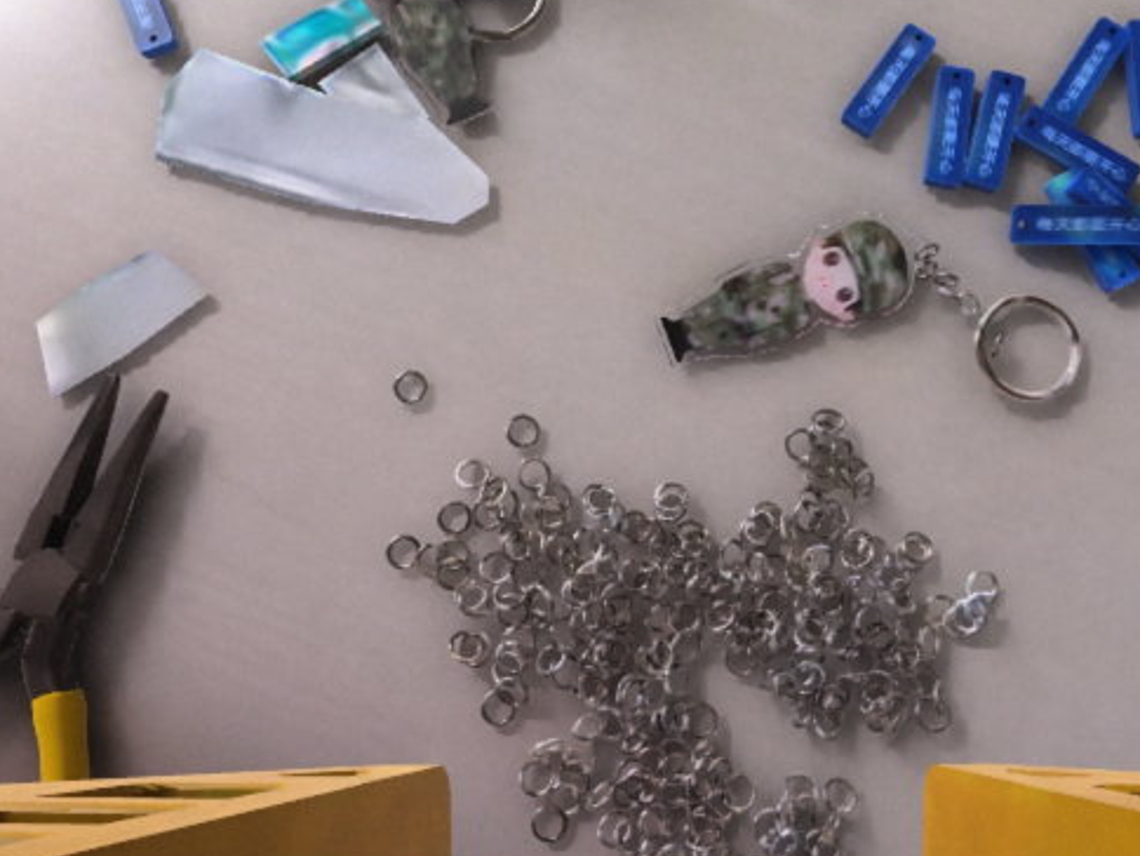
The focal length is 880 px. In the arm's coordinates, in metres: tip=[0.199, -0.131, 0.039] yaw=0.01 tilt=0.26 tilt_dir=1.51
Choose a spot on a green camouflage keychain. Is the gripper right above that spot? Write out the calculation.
Green camouflage keychain: at (835, 278)
Spot straight below the gripper: (666, 691)
Error right in the image: about 0.038 m
Error up in the image: about 0.091 m
Image right, in the arm's axes = (cos(yaw), sin(yaw)) = (cos(0.01), sin(0.01)) = (1.000, 0.010)
Image up, in the arm's axes = (-sin(yaw), cos(yaw)) = (-0.010, 1.000)
Move = error right * image right + error up * image up = 0.038 * (1.000, 0.010) + 0.091 * (-0.010, 1.000) = (0.037, 0.091) m
New position = tip + move = (0.199, -0.131) + (0.037, 0.091) = (0.236, -0.040) m
Distance to move = sqrt(0.037^2 + 0.091^2) = 0.098 m
Lined up (within 0.02 m)? 0.098 >= 0.02, so no
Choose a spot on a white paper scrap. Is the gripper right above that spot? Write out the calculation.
White paper scrap: at (71, 346)
Spot straight below the gripper: (666, 691)
Error right in the image: about -0.132 m
Error up in the image: about 0.074 m
Image right, in the arm's axes = (cos(yaw), sin(yaw)) = (cos(0.01), sin(0.01)) = (1.000, 0.010)
Image up, in the arm's axes = (-sin(yaw), cos(yaw)) = (-0.010, 1.000)
Move = error right * image right + error up * image up = -0.132 * (1.000, 0.010) + 0.074 * (-0.010, 1.000) = (-0.133, 0.073) m
New position = tip + move = (0.199, -0.131) + (-0.133, 0.073) = (0.066, -0.058) m
Distance to move = sqrt((-0.133)^2 + 0.073^2) = 0.152 m
Lined up (within 0.02 m)? 0.152 >= 0.02, so no
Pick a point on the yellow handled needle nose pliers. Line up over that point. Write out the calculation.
Yellow handled needle nose pliers: at (43, 549)
Spot straight below the gripper: (666, 691)
Error right in the image: about -0.129 m
Error up in the image: about 0.029 m
Image right, in the arm's axes = (cos(yaw), sin(yaw)) = (cos(0.01), sin(0.01)) = (1.000, 0.010)
Image up, in the arm's axes = (-sin(yaw), cos(yaw)) = (-0.010, 1.000)
Move = error right * image right + error up * image up = -0.129 * (1.000, 0.010) + 0.029 * (-0.010, 1.000) = (-0.129, 0.028) m
New position = tip + move = (0.199, -0.131) + (-0.129, 0.028) = (0.070, -0.103) m
Distance to move = sqrt((-0.129)^2 + 0.028^2) = 0.132 m
Lined up to begin with (within 0.02 m)? 0.132 >= 0.02, so no
